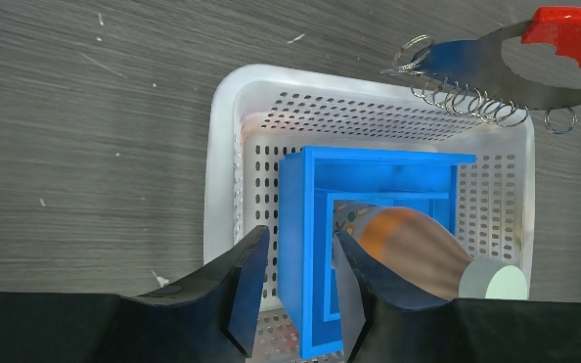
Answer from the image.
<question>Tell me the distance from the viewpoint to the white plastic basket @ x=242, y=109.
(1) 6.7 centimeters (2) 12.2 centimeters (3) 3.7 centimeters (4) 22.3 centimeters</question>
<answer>(4) 22.3 centimeters</answer>
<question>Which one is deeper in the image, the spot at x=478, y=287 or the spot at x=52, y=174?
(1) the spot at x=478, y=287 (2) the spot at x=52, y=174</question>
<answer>(2) the spot at x=52, y=174</answer>
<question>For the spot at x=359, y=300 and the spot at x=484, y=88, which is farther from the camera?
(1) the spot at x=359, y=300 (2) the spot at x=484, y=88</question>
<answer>(2) the spot at x=484, y=88</answer>
